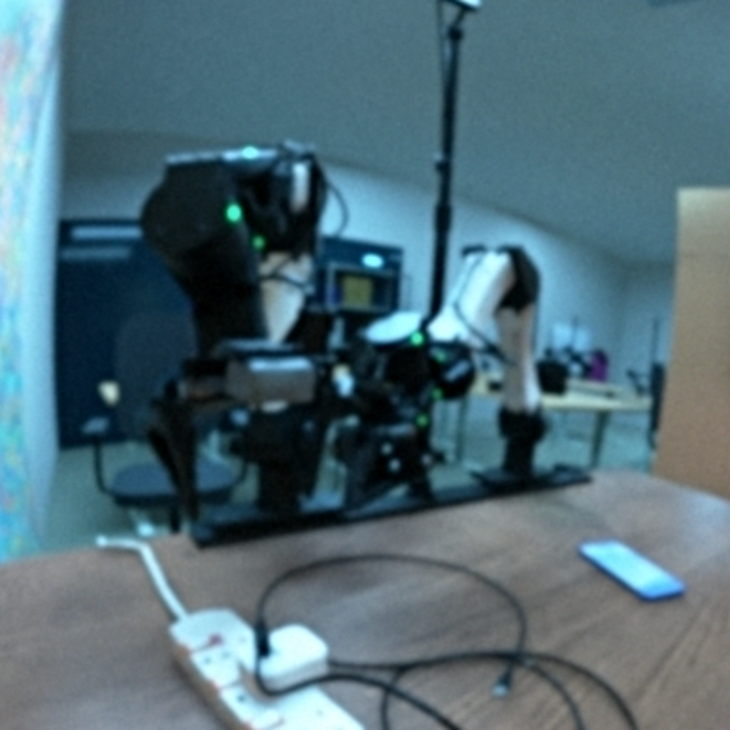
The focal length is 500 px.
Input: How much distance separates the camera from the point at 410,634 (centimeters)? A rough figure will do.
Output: Estimated at 42 centimetres.
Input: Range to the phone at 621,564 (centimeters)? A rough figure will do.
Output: Roughly 57 centimetres.
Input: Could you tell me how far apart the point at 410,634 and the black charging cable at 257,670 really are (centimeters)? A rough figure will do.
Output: 21 centimetres
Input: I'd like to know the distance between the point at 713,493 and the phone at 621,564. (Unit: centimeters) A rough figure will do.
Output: roughly 66 centimetres
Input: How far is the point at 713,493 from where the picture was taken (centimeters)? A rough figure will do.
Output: I'd estimate 100 centimetres.
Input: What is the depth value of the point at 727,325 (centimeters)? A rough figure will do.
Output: It's about 101 centimetres away.
